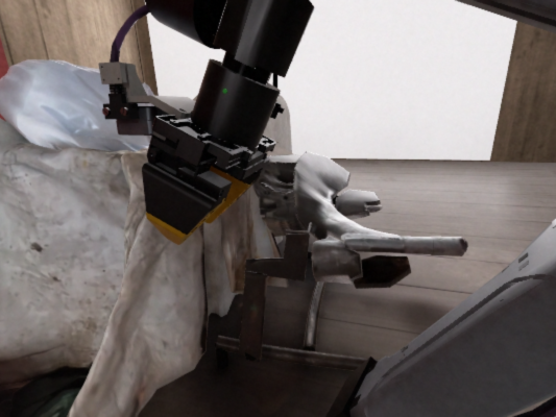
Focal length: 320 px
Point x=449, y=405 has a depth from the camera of 0.20 m.
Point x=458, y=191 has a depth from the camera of 1.42 m.
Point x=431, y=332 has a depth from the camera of 0.22 m.
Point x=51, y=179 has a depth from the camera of 0.38 m.
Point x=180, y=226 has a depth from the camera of 0.23 m.
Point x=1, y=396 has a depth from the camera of 0.48 m.
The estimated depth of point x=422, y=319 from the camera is 0.64 m.
